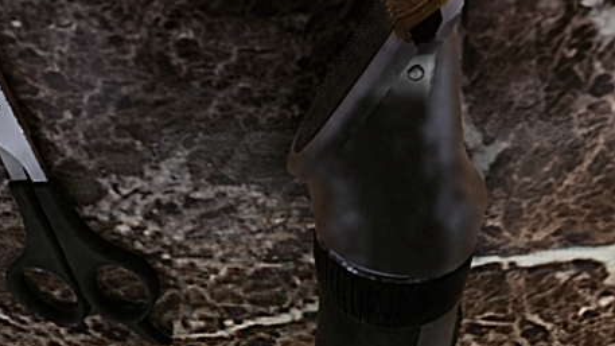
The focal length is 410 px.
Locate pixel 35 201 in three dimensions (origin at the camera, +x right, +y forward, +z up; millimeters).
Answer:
(-84, 136, -9)

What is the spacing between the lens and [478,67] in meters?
0.10

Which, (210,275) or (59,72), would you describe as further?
(210,275)

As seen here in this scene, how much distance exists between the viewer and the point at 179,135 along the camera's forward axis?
0.12 meters

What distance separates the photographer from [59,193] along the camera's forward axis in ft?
0.44

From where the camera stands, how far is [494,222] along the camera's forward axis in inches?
4.87

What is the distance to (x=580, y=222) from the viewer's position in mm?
120

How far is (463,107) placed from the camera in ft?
0.35

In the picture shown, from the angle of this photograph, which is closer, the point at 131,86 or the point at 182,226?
the point at 131,86

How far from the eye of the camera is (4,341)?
18.1 centimetres

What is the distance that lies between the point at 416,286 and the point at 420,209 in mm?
20

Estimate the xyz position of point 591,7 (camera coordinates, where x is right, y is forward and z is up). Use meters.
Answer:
(0.067, 0.093, 0.039)

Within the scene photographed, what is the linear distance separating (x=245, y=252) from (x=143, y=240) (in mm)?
35

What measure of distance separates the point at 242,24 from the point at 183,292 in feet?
0.32

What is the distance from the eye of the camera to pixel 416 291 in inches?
3.43

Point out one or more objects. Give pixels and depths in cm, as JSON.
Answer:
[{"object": "black handled scissors", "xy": [61, 251], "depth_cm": 14.5}]

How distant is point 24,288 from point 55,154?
6.0 centimetres

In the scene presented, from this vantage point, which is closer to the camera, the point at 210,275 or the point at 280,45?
the point at 280,45
